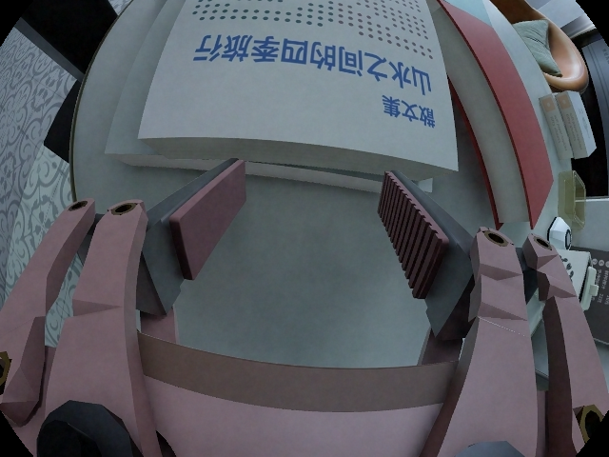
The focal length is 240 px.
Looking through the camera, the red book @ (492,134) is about 6.0 inches away.
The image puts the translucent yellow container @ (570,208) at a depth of 8.9 inches.
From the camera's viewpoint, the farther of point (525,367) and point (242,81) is point (242,81).
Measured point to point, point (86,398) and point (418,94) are 6.2 inches apart.
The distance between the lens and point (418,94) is 4.4 inches.
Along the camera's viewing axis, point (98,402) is 0.4 inches out.
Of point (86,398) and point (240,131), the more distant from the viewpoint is point (240,131).
